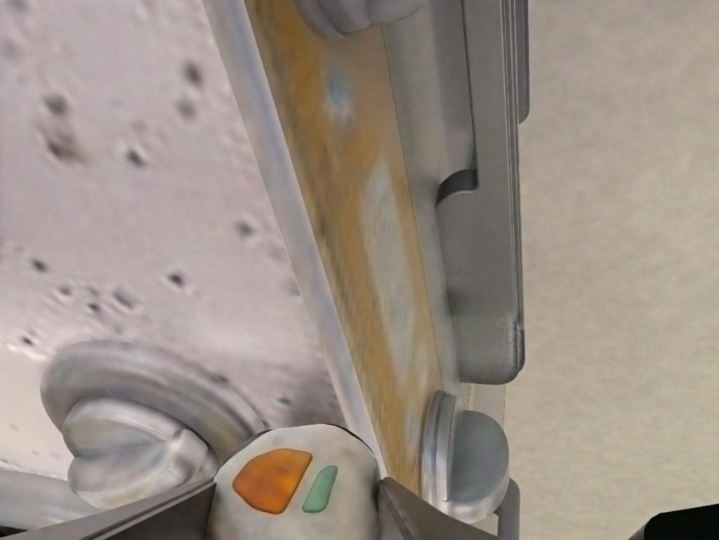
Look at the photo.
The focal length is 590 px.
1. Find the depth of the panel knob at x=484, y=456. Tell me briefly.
Approximately 22.8cm.
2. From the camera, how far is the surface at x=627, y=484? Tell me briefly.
Estimated at 113.6cm.
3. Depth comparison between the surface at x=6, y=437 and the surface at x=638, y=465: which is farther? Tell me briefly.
The surface at x=638, y=465 is further.
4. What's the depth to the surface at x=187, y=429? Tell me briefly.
About 12.2cm.
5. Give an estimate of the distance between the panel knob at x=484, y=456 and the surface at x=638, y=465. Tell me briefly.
It's about 102.1cm.
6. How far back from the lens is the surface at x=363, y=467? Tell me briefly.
It's 10.2cm away.
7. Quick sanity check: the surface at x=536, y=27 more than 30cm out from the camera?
yes
